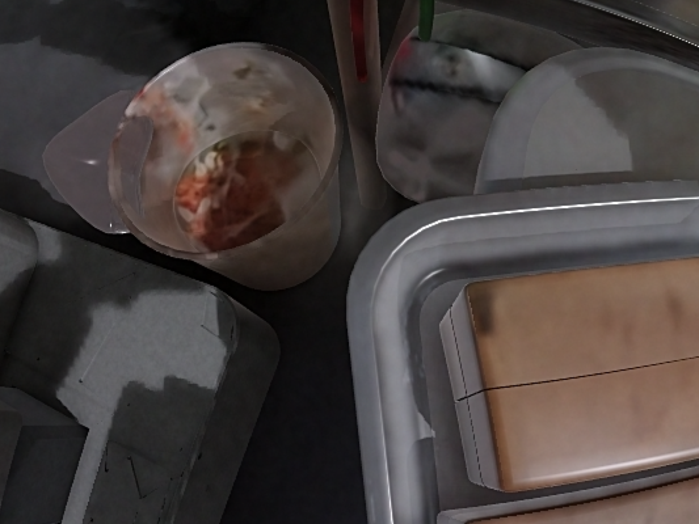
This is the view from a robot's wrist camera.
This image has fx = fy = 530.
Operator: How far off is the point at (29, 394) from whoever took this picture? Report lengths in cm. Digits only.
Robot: 51.4
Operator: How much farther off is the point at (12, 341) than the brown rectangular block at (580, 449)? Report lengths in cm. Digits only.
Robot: 40.8
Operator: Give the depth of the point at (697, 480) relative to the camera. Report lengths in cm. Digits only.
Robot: 12.0
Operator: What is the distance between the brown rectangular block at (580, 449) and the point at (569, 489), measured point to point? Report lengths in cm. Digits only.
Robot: 5.0
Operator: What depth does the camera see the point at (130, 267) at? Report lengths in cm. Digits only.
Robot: 53.9
